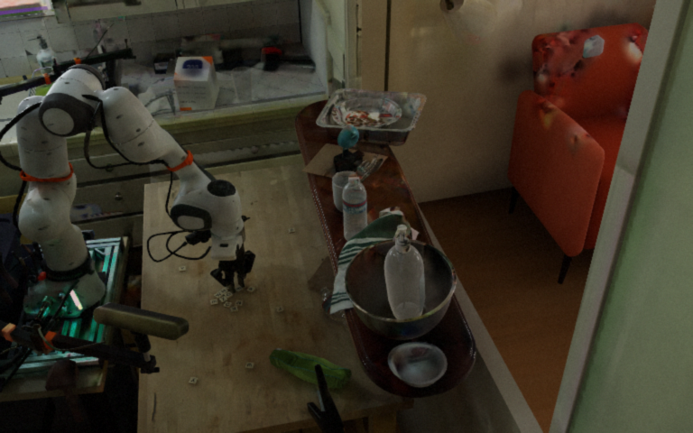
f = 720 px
Along the camera's viewing axis, the shallow dish at (416,363) is 162 centimeters out.
Comparing the clear bottle at (410,265) and the carton at (190,81), the smaller distance from the camera belongs to the clear bottle.
The distance from the shallow dish at (416,363) to the clear bottle at (410,265) is 22 centimeters.
The distance from the camera to the green pouch at (305,365) is 183 centimeters.
